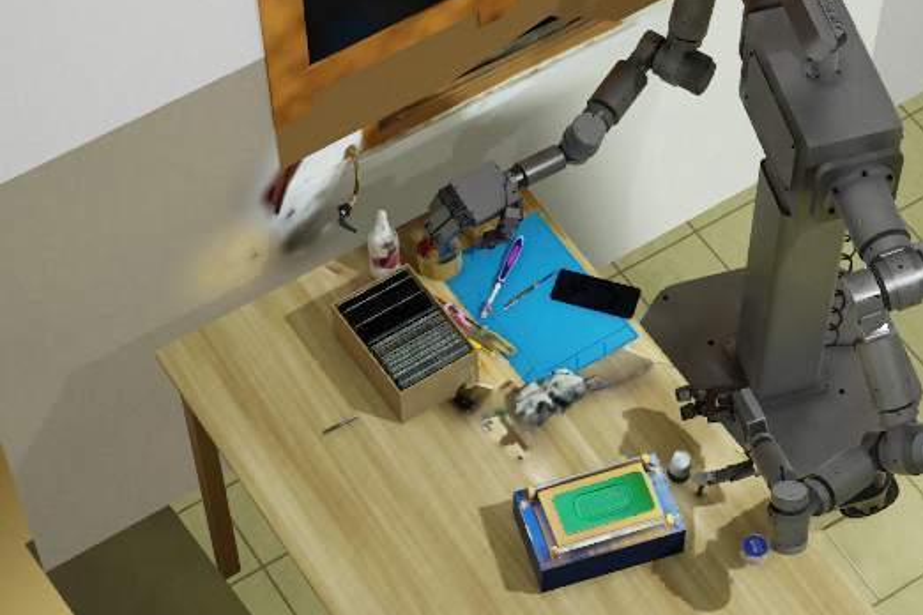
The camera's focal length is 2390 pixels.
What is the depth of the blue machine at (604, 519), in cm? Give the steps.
Actual size ≈ 27.2 cm
Endpoints: (523, 543), (673, 500)
Apparent size = √((673 - 523)² + (543 - 500)²) = 156 px
Distance = focal length × actual size / apparent size = 2390 × 27.2 / 156 = 416.7 cm
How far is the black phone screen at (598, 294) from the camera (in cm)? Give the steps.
Actual size ≈ 15.9 cm
Endpoints: (555, 283), (636, 304)
Apparent size = √((636 - 555)² + (304 - 283)²) = 84 px
Distance = focal length × actual size / apparent size = 2390 × 15.9 / 84 = 452.4 cm
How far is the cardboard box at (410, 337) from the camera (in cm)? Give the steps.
Actual size ≈ 19.2 cm
Endpoints: (363, 374), (446, 311)
Apparent size = √((446 - 363)² + (374 - 311)²) = 104 px
Distance = focal length × actual size / apparent size = 2390 × 19.2 / 104 = 441.2 cm
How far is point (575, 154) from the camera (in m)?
4.494
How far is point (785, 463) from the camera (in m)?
3.962
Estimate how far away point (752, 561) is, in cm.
418.3
